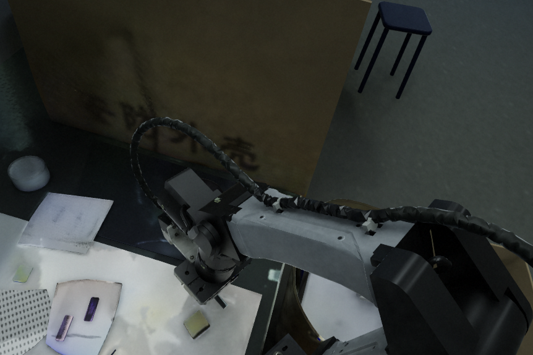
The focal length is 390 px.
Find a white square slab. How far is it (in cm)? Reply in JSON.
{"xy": [51, 219], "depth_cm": 71.1}
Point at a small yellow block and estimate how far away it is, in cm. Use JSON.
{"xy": [198, 328], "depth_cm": 62.5}
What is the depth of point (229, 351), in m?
0.618
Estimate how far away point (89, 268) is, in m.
0.668
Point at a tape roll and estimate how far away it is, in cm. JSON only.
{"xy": [35, 179], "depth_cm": 73.0}
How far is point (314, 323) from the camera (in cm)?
100.0
